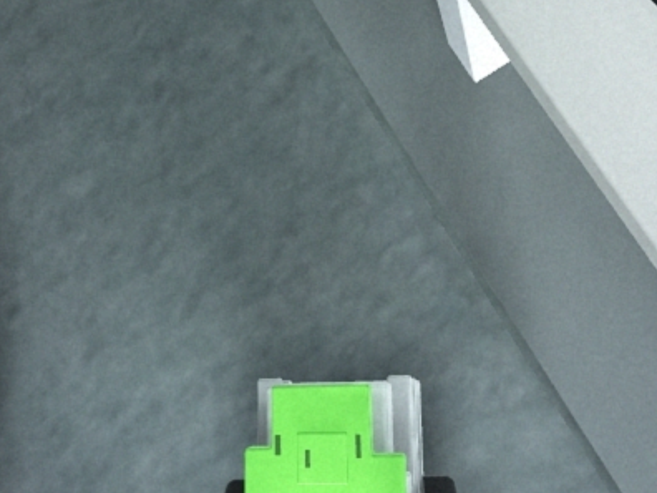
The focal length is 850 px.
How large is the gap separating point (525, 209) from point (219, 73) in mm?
746

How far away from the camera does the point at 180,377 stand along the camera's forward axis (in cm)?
20.0

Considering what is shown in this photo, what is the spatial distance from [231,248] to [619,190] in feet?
0.542

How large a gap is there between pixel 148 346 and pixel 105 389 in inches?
0.57

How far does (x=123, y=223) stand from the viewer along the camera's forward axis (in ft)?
0.689

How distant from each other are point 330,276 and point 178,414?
47 mm

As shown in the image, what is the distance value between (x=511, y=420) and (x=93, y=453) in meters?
0.096

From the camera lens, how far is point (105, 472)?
20.1cm

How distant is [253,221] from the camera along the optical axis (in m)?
0.202

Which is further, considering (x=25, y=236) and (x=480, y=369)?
(x=25, y=236)

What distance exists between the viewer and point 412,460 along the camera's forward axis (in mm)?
157

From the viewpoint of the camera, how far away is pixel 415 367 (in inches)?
7.40

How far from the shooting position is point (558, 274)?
2.947 ft

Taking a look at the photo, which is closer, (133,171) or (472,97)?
(133,171)

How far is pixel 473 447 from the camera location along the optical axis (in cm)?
18.2

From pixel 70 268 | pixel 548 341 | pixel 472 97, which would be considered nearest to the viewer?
pixel 70 268

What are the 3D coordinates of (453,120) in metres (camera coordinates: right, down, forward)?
(0.141, -0.142, 0.951)

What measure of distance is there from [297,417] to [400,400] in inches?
0.78

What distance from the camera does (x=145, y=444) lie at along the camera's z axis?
0.200 metres

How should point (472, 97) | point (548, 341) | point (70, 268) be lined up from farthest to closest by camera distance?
1. point (472, 97)
2. point (548, 341)
3. point (70, 268)

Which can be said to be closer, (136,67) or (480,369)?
(480,369)

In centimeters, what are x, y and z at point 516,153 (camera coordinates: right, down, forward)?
(20.7, -10.2, 92.9)

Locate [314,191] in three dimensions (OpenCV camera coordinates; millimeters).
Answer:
(-3, -13, 200)
